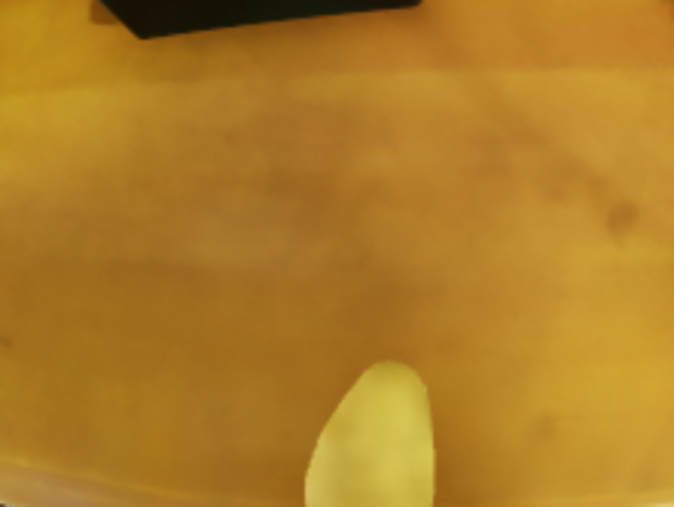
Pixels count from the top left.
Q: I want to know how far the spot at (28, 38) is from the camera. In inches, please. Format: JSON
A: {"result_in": 12.2}
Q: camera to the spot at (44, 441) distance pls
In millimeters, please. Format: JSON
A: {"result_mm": 214}
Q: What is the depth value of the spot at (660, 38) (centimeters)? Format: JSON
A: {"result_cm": 23.4}
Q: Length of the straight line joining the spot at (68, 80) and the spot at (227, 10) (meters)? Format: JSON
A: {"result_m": 0.093}
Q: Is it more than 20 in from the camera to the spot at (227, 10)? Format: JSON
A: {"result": false}
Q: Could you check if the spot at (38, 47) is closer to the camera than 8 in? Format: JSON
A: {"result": false}
